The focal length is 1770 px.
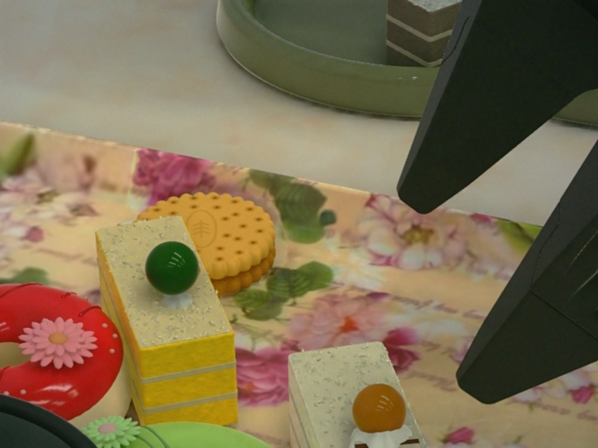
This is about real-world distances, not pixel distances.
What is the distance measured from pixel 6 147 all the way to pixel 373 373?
20.7 cm

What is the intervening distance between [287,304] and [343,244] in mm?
37

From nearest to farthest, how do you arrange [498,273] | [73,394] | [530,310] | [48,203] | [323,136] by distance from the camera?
1. [530,310]
2. [73,394]
3. [498,273]
4. [48,203]
5. [323,136]

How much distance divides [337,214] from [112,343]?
0.380ft

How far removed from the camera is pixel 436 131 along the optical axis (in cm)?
46.6

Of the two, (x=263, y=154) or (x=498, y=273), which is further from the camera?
(x=263, y=154)

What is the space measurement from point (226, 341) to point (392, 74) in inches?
7.61

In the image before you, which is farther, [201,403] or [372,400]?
[201,403]

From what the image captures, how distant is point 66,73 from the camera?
2.277 feet

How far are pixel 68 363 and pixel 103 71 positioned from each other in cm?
24.1

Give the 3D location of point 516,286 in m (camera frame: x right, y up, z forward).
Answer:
(0.048, -0.014, 0.388)

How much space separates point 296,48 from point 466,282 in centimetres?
14.6

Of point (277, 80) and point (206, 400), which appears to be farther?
point (277, 80)

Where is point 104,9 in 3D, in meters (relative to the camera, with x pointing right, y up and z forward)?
(-0.081, 0.090, 0.742)

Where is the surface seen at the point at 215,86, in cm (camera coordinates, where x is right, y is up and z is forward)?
(-3.2, 5.3, 68.3)

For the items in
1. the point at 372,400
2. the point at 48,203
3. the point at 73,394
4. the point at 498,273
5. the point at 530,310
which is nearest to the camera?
the point at 530,310

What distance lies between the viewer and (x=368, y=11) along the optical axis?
2.376 ft

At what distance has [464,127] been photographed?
0.467 metres

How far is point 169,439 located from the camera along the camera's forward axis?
0.451 metres

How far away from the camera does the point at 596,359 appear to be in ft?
1.296

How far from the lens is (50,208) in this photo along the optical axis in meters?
0.603

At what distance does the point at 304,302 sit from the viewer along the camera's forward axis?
0.553 meters

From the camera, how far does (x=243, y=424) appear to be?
0.503m
